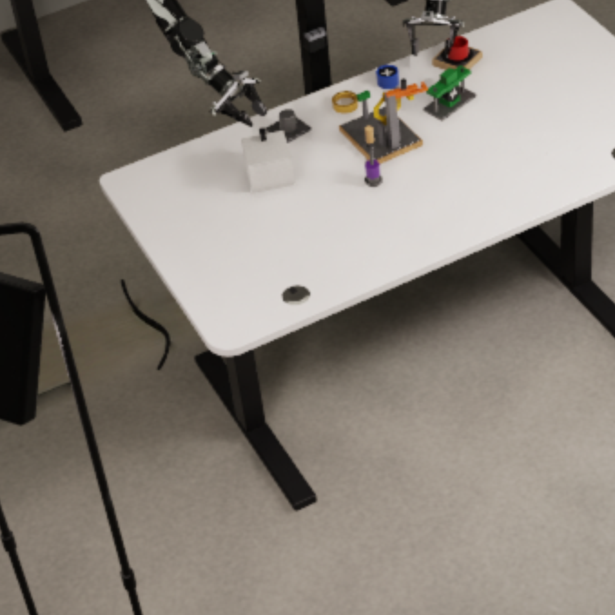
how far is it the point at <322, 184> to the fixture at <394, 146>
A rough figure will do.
22 cm

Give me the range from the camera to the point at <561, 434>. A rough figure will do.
473 cm

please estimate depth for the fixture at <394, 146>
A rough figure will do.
448 cm

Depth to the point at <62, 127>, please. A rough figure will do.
591 cm

